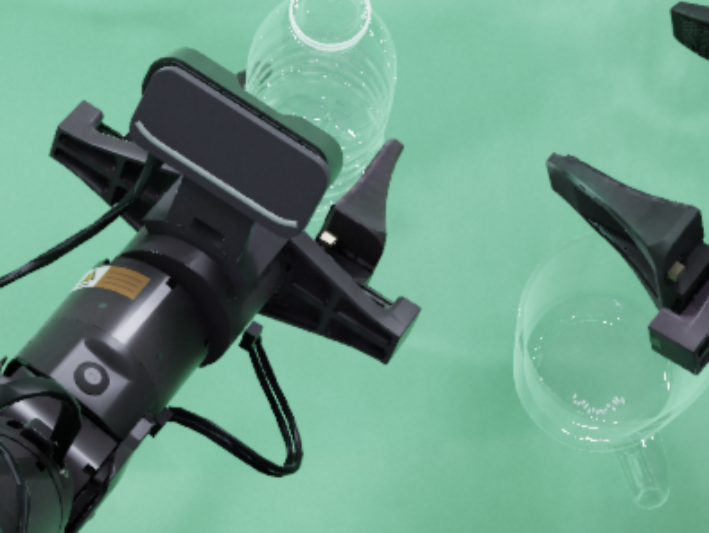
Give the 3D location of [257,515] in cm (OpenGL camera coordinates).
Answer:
(-4.4, -11.3, -123.3)

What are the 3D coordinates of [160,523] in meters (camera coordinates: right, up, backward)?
(-0.087, -0.116, -1.230)

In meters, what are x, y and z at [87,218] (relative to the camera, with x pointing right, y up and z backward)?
(-0.125, 0.023, -1.273)

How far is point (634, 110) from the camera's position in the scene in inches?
51.49

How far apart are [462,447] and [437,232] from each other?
0.343ft

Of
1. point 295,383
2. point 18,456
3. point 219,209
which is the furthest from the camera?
point 295,383

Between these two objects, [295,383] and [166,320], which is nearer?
[166,320]

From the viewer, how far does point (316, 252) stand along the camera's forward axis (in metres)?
1.08

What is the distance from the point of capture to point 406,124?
1298 mm

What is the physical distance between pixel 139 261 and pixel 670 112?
0.35m

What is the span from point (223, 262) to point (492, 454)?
0.24 m

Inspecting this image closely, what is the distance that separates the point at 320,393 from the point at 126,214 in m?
0.18

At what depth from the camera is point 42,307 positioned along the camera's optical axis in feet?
4.13

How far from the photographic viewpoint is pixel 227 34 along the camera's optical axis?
130.7cm

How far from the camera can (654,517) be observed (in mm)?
1245

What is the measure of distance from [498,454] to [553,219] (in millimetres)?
118

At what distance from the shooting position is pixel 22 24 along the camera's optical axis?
1.30 m

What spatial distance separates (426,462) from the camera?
4.090 feet

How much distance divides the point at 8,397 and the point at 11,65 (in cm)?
39.1

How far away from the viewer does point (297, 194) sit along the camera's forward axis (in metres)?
1.02

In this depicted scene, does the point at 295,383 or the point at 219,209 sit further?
the point at 295,383

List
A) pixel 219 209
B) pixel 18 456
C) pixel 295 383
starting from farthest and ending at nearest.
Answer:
pixel 295 383 → pixel 219 209 → pixel 18 456
